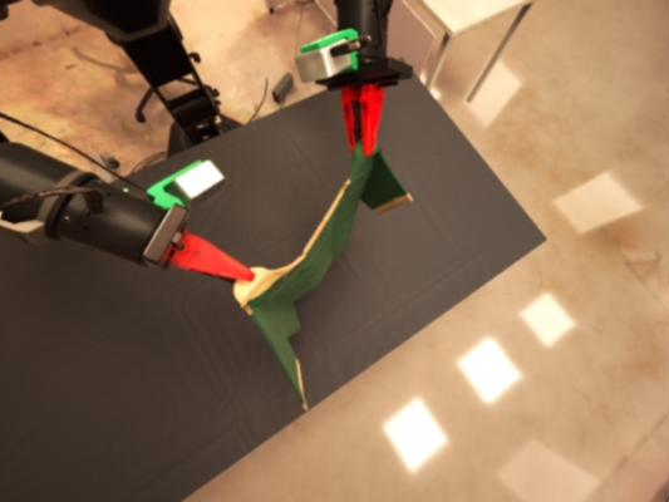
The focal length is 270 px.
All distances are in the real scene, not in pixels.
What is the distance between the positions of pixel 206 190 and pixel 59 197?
99mm

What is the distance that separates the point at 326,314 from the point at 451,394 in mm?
1259

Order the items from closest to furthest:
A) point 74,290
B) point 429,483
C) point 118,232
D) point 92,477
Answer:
point 118,232 < point 92,477 < point 74,290 < point 429,483

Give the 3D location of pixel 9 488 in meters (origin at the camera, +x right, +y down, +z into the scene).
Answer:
(-0.730, 0.538, 0.662)

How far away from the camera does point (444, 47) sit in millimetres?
1403

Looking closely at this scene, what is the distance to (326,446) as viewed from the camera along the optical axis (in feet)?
4.86

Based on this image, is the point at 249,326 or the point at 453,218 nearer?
the point at 249,326

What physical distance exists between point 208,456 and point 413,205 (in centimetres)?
89.4

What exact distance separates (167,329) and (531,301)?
2.03 metres

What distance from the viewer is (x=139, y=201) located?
24.4cm

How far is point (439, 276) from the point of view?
81.8 cm

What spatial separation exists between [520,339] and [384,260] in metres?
1.44

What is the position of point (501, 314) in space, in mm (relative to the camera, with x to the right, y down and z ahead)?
(1107, 416, 1697)

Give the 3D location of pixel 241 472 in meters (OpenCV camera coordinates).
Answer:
(-0.476, 1.159, 1.446)

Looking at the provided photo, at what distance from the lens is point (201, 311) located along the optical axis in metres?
0.78

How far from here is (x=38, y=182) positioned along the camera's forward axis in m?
0.21

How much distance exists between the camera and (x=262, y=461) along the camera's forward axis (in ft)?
4.79

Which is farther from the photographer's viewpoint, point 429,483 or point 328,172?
point 429,483

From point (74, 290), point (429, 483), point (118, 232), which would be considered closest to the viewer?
point (118, 232)

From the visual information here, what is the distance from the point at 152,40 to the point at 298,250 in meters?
0.78

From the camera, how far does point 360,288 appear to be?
80.4cm

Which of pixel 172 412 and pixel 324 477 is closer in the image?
pixel 172 412

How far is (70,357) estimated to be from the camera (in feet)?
2.43
